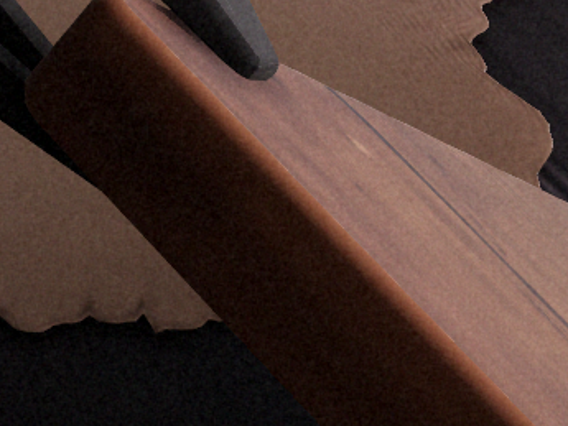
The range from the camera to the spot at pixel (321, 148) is 22.5 inches.
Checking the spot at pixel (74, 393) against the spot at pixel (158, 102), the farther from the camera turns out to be the spot at pixel (74, 393).
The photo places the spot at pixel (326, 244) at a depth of 21.0 inches.
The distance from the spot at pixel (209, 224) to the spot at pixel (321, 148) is 1.4 inches.
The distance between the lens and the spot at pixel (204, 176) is 21.4 inches.
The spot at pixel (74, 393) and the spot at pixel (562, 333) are 8.3 inches apart.
